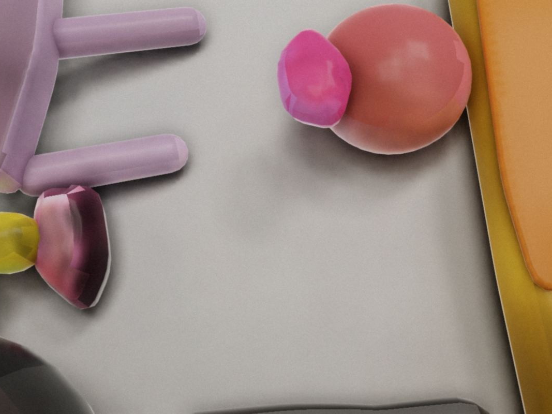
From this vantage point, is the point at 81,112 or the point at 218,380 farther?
the point at 81,112

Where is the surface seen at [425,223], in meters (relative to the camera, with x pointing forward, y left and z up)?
(0.211, -0.048, -0.005)

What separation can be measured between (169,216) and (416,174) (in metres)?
0.081

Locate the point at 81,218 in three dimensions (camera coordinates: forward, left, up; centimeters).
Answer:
(19.3, 5.6, -0.3)

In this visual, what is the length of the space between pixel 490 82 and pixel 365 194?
5.2cm

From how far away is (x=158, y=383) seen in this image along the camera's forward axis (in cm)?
19.7

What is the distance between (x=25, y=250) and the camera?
188 millimetres

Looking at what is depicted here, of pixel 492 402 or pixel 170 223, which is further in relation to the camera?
pixel 170 223

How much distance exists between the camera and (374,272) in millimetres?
206

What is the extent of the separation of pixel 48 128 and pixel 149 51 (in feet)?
0.147

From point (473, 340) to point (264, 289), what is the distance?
65 mm

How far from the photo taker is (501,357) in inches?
7.65

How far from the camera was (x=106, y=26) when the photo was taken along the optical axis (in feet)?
0.720

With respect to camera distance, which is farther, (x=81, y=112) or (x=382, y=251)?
(x=81, y=112)

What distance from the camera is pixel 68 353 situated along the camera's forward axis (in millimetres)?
202

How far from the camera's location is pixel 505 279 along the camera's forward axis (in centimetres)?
18.5

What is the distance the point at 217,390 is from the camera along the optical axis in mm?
195
